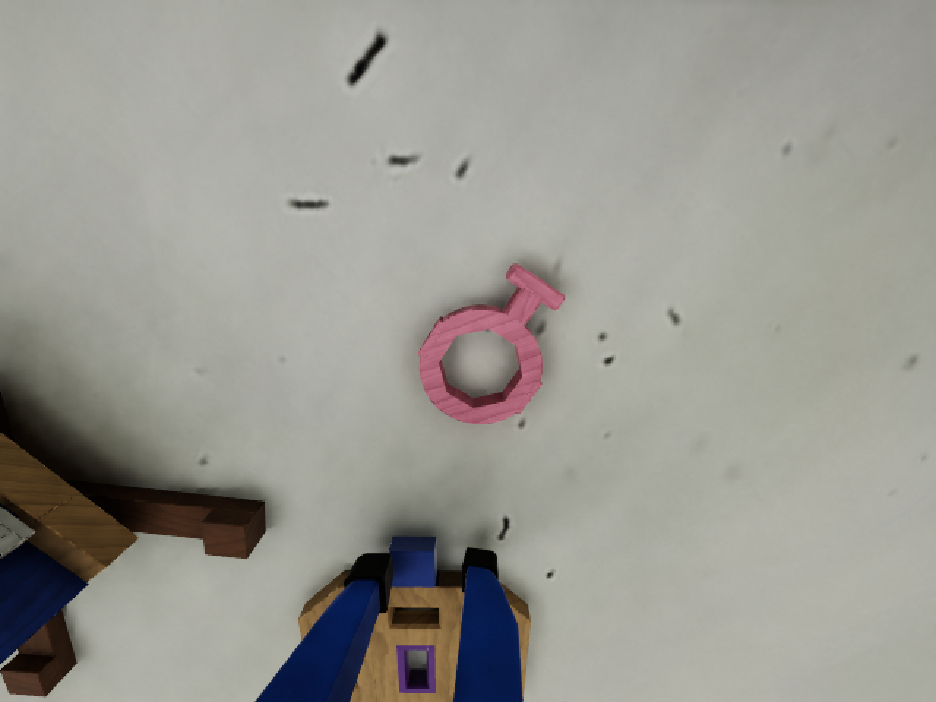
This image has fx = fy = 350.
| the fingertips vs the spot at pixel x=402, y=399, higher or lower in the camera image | Lower. |
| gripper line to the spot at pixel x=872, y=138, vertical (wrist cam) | Up by 13.4 centimeters. |
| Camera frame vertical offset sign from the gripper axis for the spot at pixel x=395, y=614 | Down. |
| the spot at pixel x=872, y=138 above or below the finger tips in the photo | Above. |
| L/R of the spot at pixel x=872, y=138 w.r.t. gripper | Right. |
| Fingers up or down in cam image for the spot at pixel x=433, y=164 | Up. |
